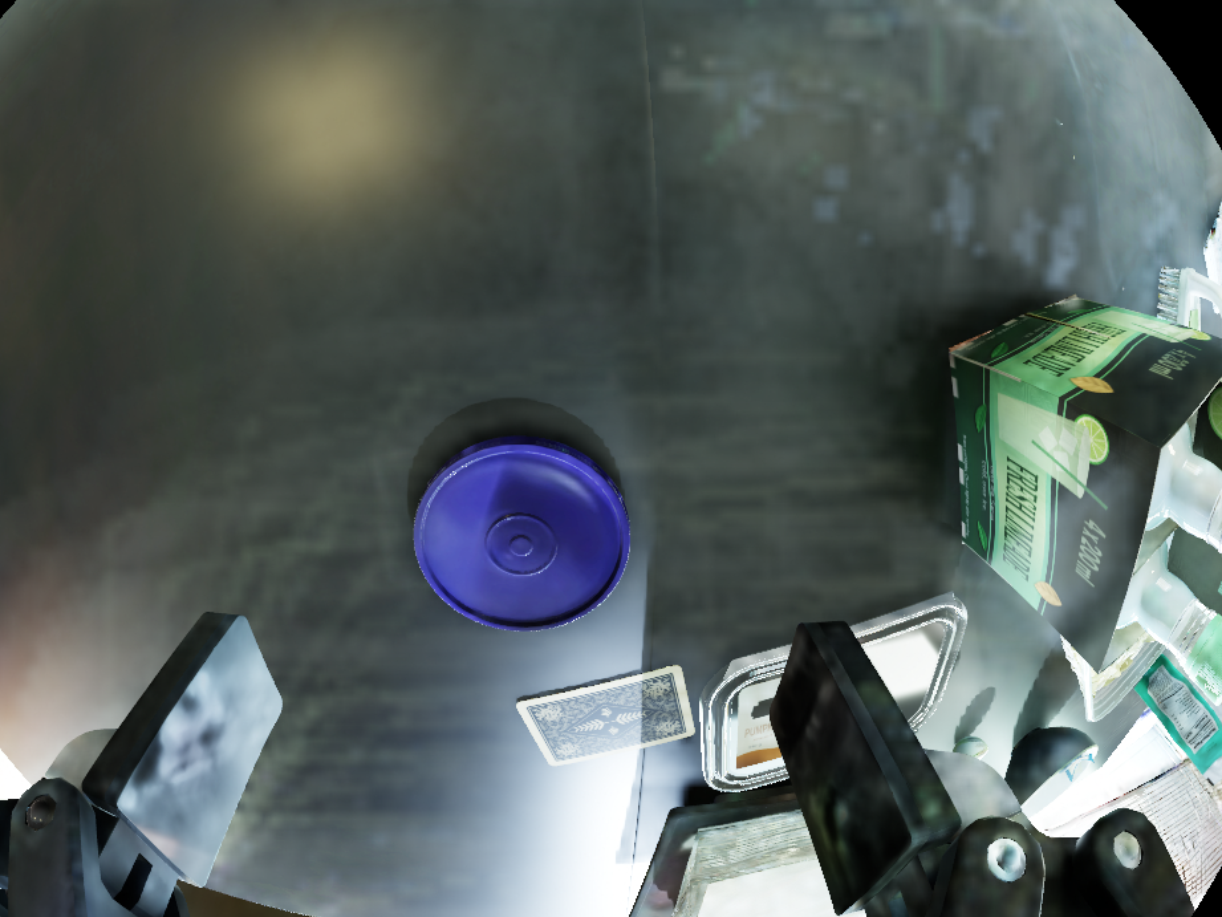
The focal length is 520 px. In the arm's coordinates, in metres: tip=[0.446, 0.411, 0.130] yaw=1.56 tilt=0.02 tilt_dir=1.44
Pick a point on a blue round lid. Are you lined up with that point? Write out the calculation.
Blue round lid: at (543, 503)
Spot straight below the gripper: (537, 416)
Gap right in the image ≈ 0.001 m
Gap up in the image ≈ -0.033 m
Image right, in the arm's axes = (cos(yaw), sin(yaw)) = (cos(1.56), sin(1.56)) = (0.011, 1.000)
Image up, in the arm's axes = (-sin(yaw), cos(yaw)) = (-1.000, 0.011)
Move = gap right × image right + gap up × image up = 0.001 × (0.011, 1.000) + (-0.033) × (-1.000, 0.011) = (0.033, 0.001) m
Goal = tip + move = (0.446, 0.411) + (0.033, 0.001) = (0.479, 0.412) m
Distance to move = √(0.033² + 0.001²) = 0.033 m
Lined up (within 0.02 m)? 0.033 ≥ 0.02, so no
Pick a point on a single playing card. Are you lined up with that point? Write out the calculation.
Single playing card: at (662, 698)
Spot straight below the gripper: (537, 416)
Gap right in the image ≈ 0.063 m
Gap up in the image ≈ -0.151 m
Image right, in the arm's axes = (cos(yaw), sin(yaw)) = (cos(1.56), sin(1.56)) = (0.011, 1.000)
Image up, in the arm's axes = (-sin(yaw), cos(yaw)) = (-1.000, 0.011)
Move = gap right × image right + gap up × image up = 0.063 × (0.011, 1.000) + (-0.151) × (-1.000, 0.011) = (0.152, 0.061) m
Goal = tip + move = (0.446, 0.411) + (0.152, 0.061) = (0.598, 0.472) m
Distance to move = √(0.152² + 0.061²) = 0.164 m
Lined up (within 0.02 m)? 0.164 ≥ 0.02, so no
